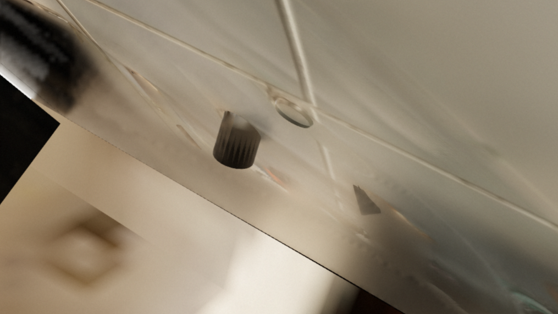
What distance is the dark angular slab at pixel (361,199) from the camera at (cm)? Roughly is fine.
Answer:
65 centimeters
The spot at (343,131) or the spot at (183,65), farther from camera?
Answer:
The spot at (183,65)
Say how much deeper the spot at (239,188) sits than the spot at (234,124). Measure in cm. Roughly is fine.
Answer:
42 centimeters
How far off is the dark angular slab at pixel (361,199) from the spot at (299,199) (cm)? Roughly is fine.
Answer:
21 centimeters
